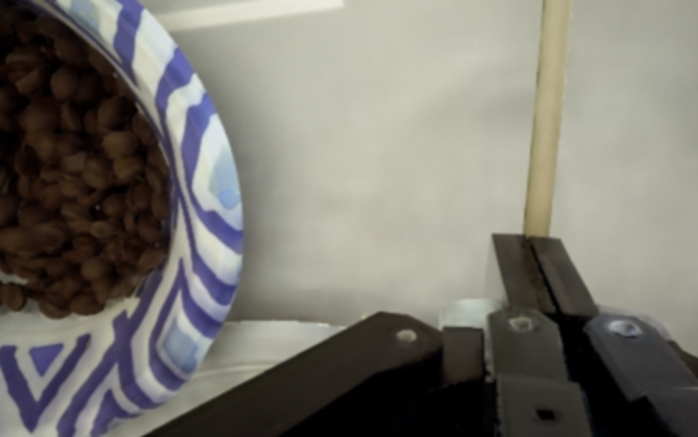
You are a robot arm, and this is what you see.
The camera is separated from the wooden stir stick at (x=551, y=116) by 15.3 cm.
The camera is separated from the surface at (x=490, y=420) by 9.9 cm.
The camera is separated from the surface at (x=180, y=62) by 18.9 cm.
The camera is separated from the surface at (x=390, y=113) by 23.0 cm.
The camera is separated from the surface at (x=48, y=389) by 23.6 cm.
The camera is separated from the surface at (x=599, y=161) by 23.3 cm.
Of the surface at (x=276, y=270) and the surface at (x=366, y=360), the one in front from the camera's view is the surface at (x=366, y=360).
